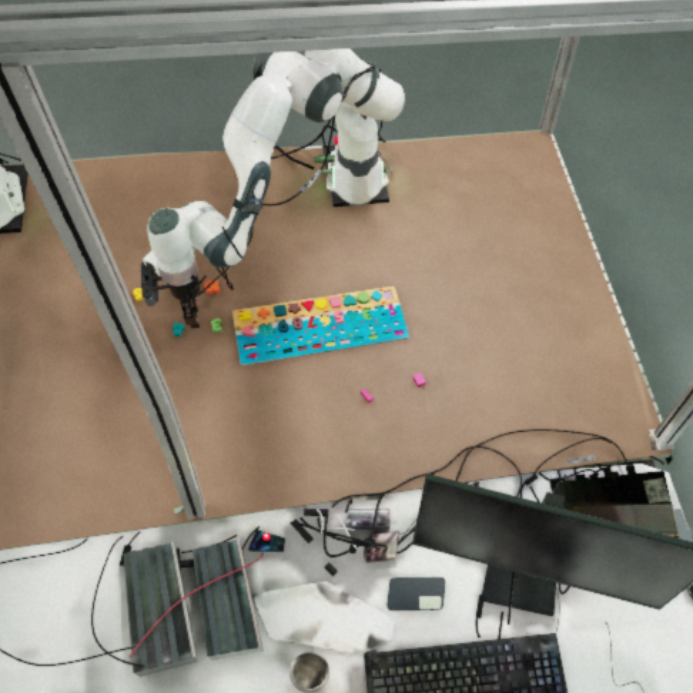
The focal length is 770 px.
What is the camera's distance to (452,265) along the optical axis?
2.208 m

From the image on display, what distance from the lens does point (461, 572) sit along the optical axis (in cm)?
170.7

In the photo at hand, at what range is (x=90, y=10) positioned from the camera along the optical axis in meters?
0.808

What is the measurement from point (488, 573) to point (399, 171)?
4.226ft

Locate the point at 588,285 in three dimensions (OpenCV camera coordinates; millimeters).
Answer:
(692, -173, 2166)

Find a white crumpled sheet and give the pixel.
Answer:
(317, 615)

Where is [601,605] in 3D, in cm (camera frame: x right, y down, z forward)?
(57.2, 58.0, 165.8)

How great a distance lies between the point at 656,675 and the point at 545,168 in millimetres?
1532

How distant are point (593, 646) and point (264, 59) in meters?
1.482

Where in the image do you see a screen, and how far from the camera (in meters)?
[508, 536], 1.430 meters

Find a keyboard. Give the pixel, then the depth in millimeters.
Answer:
[492, 668], 1565 millimeters

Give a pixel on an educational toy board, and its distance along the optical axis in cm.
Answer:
[317,338], 205.7 cm

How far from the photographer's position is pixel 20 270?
7.217 ft

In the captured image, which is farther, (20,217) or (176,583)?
(20,217)

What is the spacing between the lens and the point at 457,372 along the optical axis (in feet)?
6.569

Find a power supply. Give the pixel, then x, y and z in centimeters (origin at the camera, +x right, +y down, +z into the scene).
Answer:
[233,591], at (-24.0, 52.3, 164.0)

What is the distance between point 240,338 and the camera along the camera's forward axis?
2.058m

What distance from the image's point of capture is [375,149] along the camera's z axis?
87.62 inches

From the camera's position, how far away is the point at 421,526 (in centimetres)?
150.9

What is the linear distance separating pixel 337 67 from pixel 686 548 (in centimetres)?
127.7

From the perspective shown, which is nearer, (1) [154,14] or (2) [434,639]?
(1) [154,14]

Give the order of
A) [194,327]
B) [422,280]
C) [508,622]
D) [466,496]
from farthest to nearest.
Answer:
[422,280], [194,327], [508,622], [466,496]
